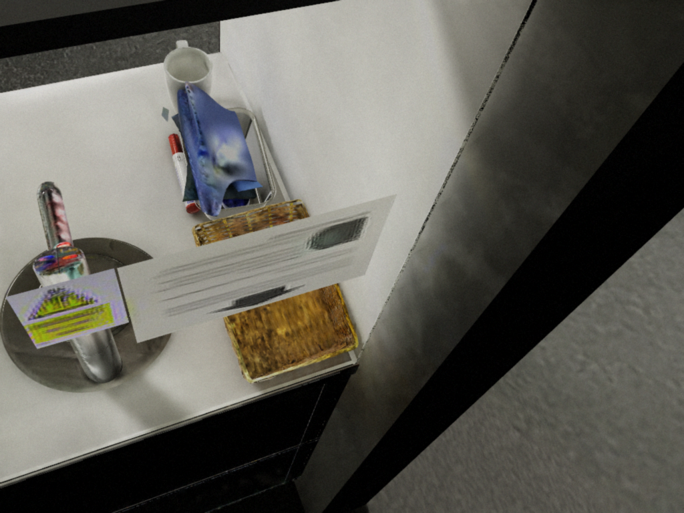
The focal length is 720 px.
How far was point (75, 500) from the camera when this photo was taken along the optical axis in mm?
1051

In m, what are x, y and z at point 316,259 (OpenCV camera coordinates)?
(-0.022, 0.003, 0.634)

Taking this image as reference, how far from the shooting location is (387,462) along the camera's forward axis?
1218mm

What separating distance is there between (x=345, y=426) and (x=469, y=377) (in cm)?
36.5

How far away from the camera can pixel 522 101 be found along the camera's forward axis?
1.545 feet

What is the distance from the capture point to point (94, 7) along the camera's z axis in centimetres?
31.4

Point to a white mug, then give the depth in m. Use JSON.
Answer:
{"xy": [187, 64], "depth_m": 1.088}

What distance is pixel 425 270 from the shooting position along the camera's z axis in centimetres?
68.9

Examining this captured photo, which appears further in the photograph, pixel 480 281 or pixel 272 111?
pixel 272 111

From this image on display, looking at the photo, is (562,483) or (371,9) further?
(562,483)

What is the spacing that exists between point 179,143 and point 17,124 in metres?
0.240

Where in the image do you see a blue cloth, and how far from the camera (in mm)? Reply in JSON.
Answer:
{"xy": [217, 146], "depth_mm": 1034}

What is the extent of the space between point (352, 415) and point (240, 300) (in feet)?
1.607

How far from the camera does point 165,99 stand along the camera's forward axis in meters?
1.138

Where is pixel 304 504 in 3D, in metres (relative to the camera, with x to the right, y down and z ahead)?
(-0.090, 0.590, 1.720)

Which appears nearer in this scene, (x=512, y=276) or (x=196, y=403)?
(x=512, y=276)

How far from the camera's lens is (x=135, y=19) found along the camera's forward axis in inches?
12.80

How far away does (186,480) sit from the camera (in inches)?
47.95

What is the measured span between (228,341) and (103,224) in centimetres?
24.9
